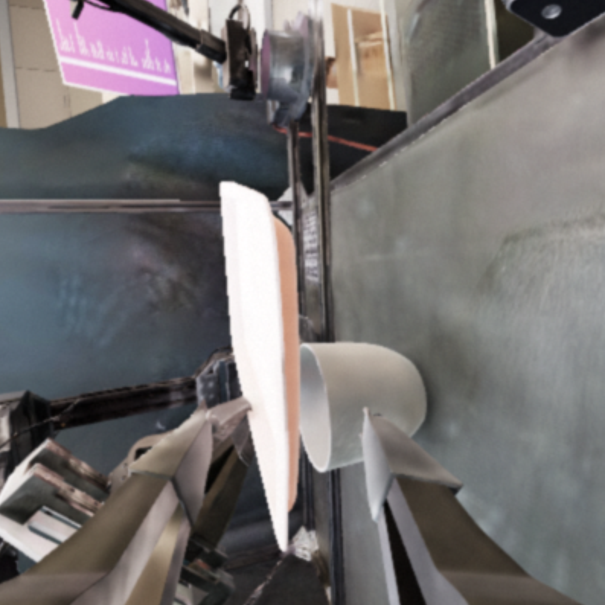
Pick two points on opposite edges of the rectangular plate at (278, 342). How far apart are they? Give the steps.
Actual size ≈ 14.0 cm
Edges: (255, 190), (282, 551)
Apparent size = sqrt((282 - 255)^2 + (551 - 190)^2) = 362 px
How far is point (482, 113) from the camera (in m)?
0.265
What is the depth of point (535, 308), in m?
0.232
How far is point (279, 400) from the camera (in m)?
0.117
